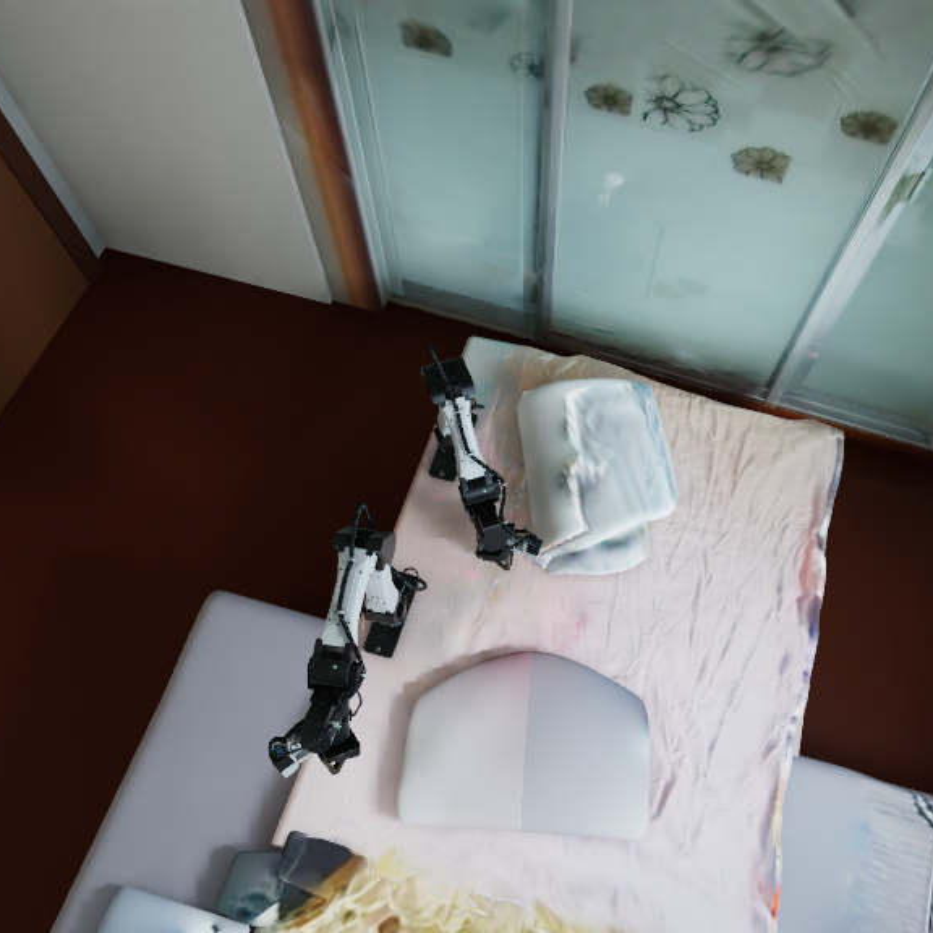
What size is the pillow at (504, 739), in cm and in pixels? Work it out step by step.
Real size ≈ 51.6 cm
Edges: (408, 733), (649, 750)
Size in the image = √((649 − 408)² + (750 − 733)²) = 242 px
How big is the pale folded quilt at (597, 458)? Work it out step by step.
Real size ≈ 48.5 cm
Edges: (587, 379), (612, 573)
Size in the image = √((612 − 587)² + (573 − 379)²) = 196 px
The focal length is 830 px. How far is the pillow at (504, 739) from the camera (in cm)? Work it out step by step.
Distance from the camera = focal length × real size / size in the image = 830 × 51.6 / 242 = 177.0 cm
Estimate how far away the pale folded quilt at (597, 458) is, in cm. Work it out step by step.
Distance from the camera = focal length × real size / size in the image = 830 × 48.5 / 196 = 205.4 cm
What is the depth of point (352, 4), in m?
1.914
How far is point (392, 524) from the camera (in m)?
2.468
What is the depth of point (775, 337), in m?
2.411
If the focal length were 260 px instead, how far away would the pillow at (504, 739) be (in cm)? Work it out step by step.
Distance from the camera = focal length × real size / size in the image = 260 × 51.6 / 242 = 55.4 cm
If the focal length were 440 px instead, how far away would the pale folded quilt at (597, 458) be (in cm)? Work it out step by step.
Distance from the camera = focal length × real size / size in the image = 440 × 48.5 / 196 = 108.9 cm
